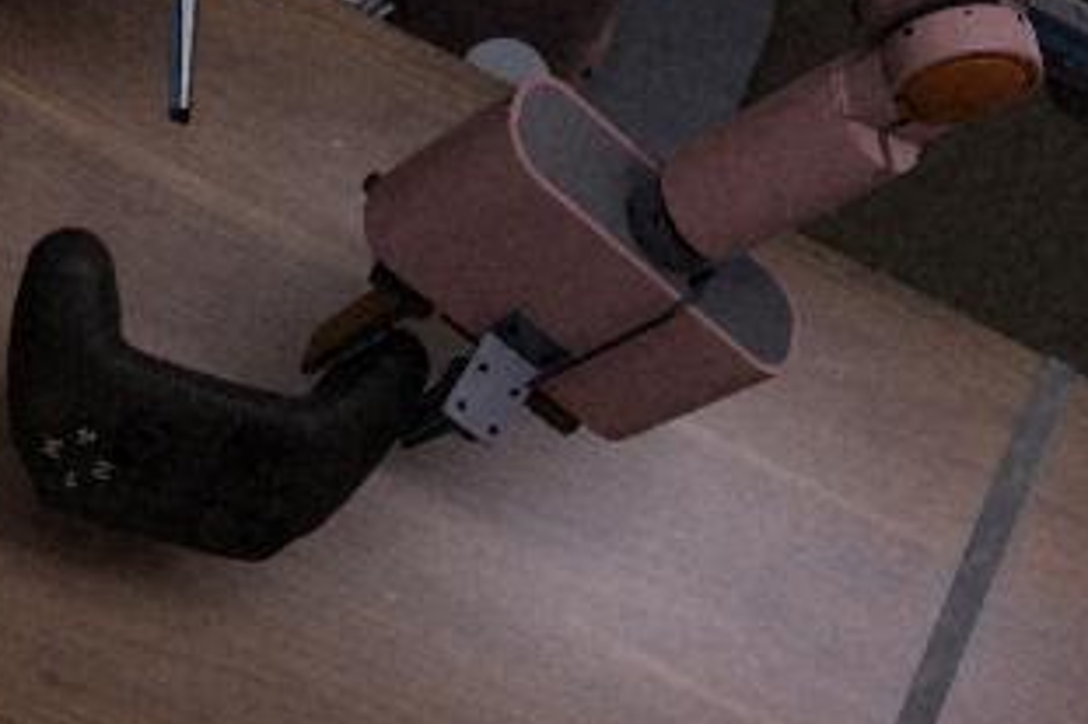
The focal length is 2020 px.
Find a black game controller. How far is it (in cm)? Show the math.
Pixel: (187, 435)
Opposite edges: (7, 351), (377, 467)
Apparent size = √((377 − 7)² + (467 − 351)²) = 388 px
Actual size ≈ 14.8 cm
Distance from the camera = focal length × actual size / apparent size = 2020 × 14.8 / 388 = 77.1 cm
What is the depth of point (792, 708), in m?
0.94
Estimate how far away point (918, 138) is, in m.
0.67
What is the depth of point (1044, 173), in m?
1.99
